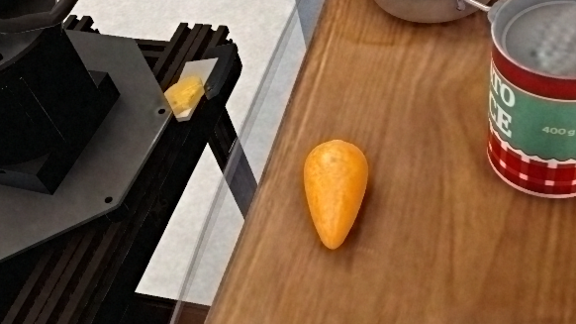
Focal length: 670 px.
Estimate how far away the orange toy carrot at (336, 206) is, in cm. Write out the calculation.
Physical size ≈ 5.4 cm
Edge pixels: (336, 139), (336, 248)
Size in the image = 248 - 139 = 109 px
Distance = focal length * physical size / size in the image = 670 * 5.4 / 109 = 33.2 cm
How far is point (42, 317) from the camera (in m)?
0.38
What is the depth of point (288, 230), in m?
0.34
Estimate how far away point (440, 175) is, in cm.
35.3
